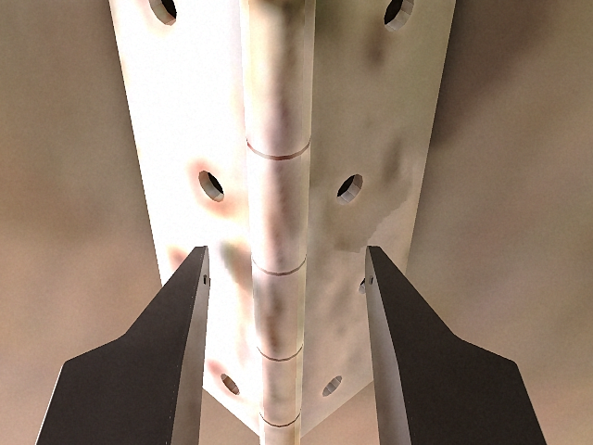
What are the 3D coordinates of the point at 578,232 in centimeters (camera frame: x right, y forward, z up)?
(5.0, 12.8, -0.2)

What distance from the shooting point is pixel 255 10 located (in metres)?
0.068

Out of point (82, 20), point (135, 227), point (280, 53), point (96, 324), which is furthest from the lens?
point (96, 324)

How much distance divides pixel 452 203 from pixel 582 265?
3.1cm

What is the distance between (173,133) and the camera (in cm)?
10.0

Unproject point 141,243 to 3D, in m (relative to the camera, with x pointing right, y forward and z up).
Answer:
(-0.028, 0.129, -0.004)

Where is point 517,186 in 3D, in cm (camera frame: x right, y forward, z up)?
(3.7, 12.0, 0.6)

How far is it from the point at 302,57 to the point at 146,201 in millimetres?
55

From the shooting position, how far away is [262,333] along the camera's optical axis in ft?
0.343

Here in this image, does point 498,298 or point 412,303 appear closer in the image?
point 412,303

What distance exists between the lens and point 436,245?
0.428ft

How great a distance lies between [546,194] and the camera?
12.2 centimetres

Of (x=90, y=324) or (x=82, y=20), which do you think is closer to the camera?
(x=82, y=20)

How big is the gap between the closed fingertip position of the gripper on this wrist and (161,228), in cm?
2.4

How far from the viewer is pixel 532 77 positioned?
0.105 meters

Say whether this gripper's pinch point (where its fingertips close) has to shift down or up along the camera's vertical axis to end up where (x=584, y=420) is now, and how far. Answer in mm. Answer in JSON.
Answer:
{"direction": "down", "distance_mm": 42}

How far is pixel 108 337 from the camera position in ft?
0.491

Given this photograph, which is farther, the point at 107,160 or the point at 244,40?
the point at 107,160

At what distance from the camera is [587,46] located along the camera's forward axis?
10.1 centimetres

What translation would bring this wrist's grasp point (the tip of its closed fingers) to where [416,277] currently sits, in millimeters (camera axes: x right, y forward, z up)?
(24, 26, -4)

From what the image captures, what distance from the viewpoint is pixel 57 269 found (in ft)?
0.440

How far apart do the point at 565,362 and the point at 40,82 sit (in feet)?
0.395

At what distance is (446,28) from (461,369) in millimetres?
46

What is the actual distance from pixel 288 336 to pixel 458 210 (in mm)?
40

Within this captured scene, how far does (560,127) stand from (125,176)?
6.9cm

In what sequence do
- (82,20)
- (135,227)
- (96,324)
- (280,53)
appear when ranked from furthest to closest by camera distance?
1. (96,324)
2. (135,227)
3. (82,20)
4. (280,53)

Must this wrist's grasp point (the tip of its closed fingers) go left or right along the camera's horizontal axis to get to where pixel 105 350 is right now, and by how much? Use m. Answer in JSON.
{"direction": "left", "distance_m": 0.020}
